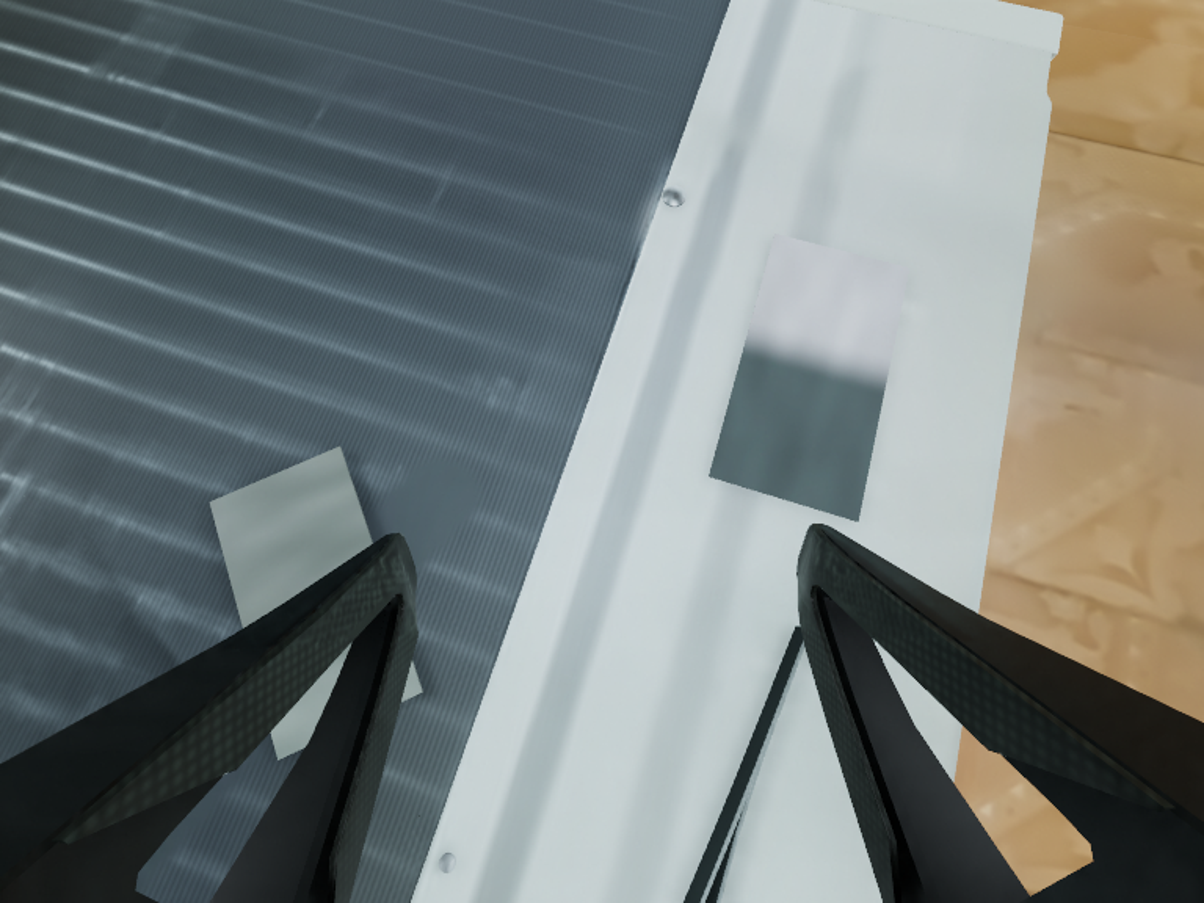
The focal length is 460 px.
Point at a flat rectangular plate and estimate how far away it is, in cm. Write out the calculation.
Pixel: (803, 406)
Endpoints: (739, 358), (883, 394)
Apparent size = √((883 − 739)² + (394 − 358)²) = 148 px
Physical size ≈ 5.4 cm
Distance from the camera = focal length × physical size / apparent size = 460 × 5.4 / 148 = 16.8 cm
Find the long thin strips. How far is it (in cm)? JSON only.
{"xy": [723, 836], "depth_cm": 14.1}
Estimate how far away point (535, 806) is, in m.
0.147
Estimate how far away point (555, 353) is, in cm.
18.1
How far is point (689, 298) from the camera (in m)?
0.183
